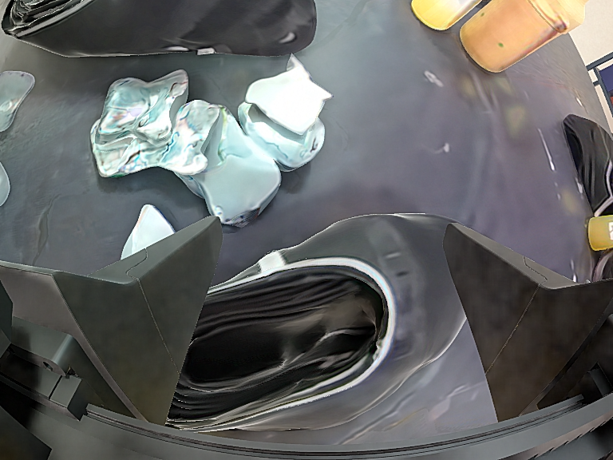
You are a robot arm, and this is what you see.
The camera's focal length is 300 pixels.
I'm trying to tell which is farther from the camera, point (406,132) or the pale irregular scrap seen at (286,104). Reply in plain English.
Given point (406,132) and the pale irregular scrap seen at (286,104), the farther one from the lens is point (406,132).
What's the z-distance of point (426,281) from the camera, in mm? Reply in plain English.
Relative to the camera, point (426,281) sits at a depth of 196 millimetres.
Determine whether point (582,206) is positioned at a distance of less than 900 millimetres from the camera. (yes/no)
yes
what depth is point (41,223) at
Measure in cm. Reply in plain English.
Along the camera's viewing axis, point (41,223) is 18 centimetres out.
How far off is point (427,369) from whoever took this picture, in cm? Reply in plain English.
The range from the camera to point (427,369) is 26 centimetres.
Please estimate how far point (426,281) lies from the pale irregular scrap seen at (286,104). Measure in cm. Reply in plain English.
The direct distance between point (426,281) and the pale irregular scrap seen at (286,104) works out to 17 centimetres.
